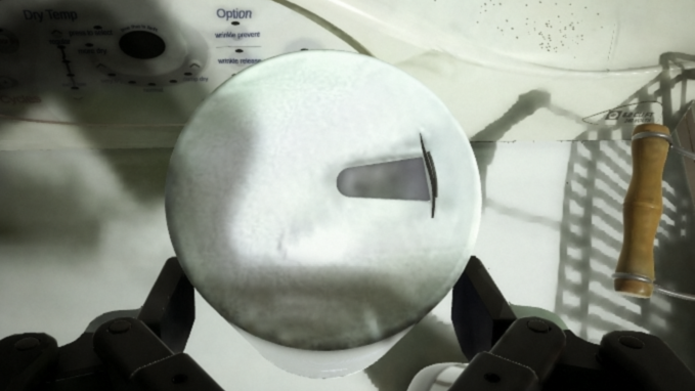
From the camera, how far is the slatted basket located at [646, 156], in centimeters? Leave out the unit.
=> 37.0
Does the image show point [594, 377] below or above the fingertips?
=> below
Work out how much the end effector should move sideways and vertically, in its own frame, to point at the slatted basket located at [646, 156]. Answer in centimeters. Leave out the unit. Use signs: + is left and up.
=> (-20.4, -1.6)
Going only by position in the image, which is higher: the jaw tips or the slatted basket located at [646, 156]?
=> the slatted basket located at [646, 156]
